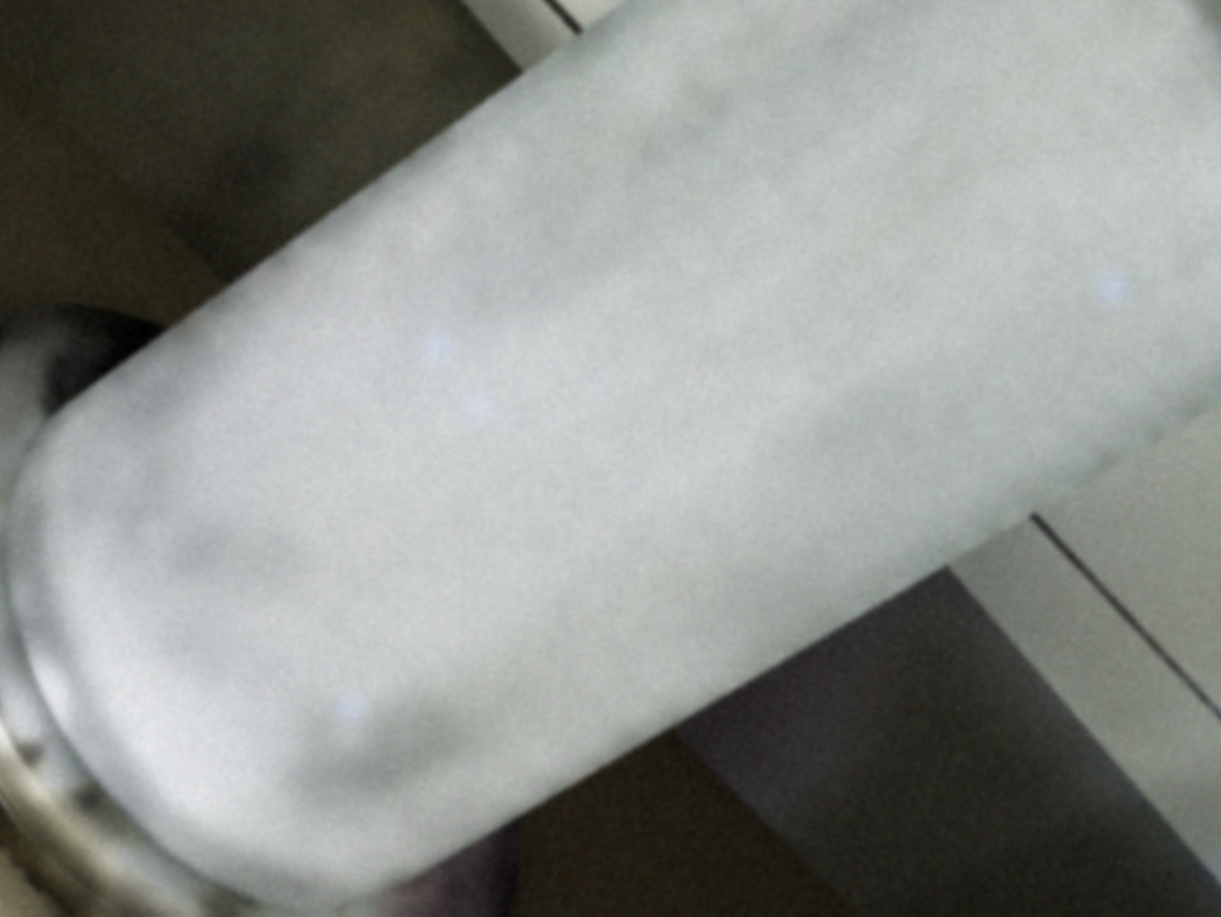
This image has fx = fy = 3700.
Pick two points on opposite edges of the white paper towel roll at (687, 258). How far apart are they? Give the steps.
Actual size ≈ 12.5 cm
Edges: (555, 52), (902, 592)
Size in pixels = √((902 - 555)² + (592 - 52)²) = 642 px
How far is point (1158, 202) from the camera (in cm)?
64.4
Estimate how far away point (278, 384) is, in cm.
73.8
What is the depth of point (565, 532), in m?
0.708
